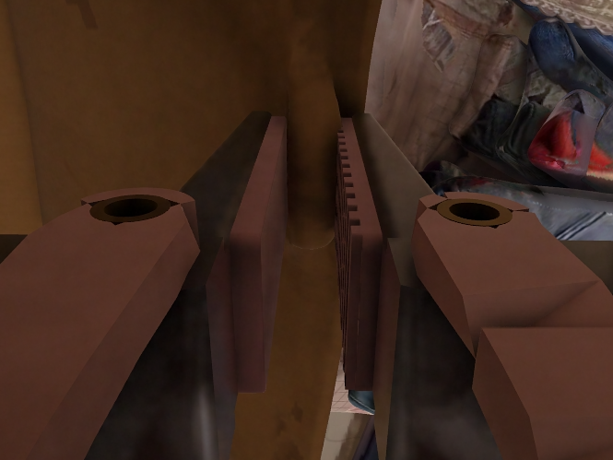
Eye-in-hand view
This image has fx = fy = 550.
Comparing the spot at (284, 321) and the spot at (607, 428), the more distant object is the spot at (284, 321).
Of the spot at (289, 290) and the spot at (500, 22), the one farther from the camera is the spot at (500, 22).
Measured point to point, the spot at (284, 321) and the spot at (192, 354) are 11.3 centimeters apart.
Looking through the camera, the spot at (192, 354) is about 4.4 centimeters away.
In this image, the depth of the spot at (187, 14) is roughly 15.0 centimeters.
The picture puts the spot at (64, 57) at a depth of 22.7 centimeters.
